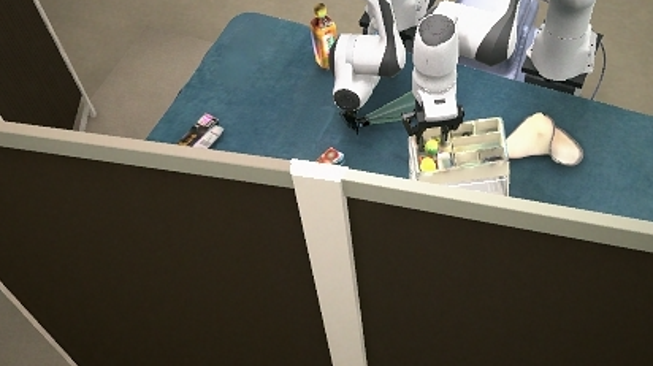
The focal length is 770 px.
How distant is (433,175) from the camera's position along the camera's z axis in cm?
168.2

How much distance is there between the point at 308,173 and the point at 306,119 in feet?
4.517

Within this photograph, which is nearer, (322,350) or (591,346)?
(591,346)

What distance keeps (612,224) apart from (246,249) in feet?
1.386

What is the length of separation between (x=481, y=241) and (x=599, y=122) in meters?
1.385

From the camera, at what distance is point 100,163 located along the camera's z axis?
833 millimetres

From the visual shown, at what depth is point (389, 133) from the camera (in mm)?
2059

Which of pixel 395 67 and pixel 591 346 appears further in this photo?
pixel 395 67

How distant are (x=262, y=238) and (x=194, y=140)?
1.246 metres

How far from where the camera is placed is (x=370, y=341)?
1052mm

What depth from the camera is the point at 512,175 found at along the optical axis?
194.7 cm

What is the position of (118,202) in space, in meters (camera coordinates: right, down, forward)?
(-0.242, 0.022, 0.895)

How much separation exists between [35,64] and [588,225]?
2383mm

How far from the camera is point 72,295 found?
1176 mm

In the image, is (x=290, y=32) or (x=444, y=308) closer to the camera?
(x=444, y=308)

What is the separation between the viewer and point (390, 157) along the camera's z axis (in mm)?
2013

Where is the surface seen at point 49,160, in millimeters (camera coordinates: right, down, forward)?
(-305, -24, 850)

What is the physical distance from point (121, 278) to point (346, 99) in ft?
3.023

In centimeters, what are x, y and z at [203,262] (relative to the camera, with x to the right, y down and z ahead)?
(-15.5, 10.0, 97.4)

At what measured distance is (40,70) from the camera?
271.2 cm

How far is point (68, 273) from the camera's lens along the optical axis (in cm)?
110.6

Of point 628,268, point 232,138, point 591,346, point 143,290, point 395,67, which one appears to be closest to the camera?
point 628,268

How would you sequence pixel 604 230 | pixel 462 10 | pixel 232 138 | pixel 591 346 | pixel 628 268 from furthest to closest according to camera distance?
pixel 232 138 → pixel 462 10 → pixel 591 346 → pixel 628 268 → pixel 604 230
